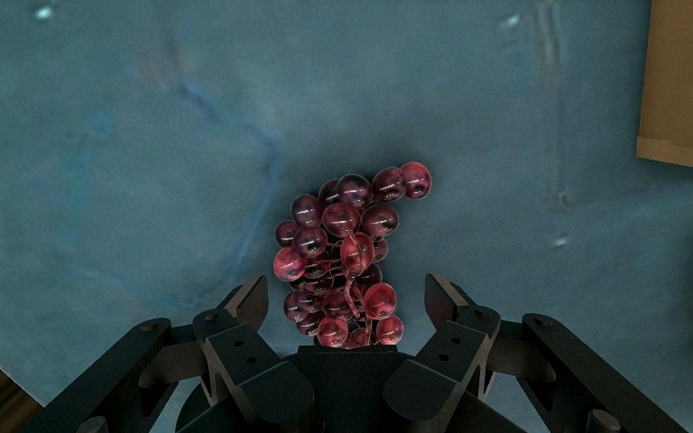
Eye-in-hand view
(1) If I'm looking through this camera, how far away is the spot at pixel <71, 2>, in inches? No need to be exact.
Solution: 5 inches
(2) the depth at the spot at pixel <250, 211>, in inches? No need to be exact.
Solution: 6 inches
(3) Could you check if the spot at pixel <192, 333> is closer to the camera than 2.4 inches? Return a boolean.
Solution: False
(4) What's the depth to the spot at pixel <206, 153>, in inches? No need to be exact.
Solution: 6 inches
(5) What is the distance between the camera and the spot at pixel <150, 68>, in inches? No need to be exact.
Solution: 5 inches
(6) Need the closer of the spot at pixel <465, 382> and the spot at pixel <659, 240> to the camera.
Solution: The spot at pixel <465, 382>
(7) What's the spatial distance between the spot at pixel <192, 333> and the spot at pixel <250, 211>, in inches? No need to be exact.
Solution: 3 inches
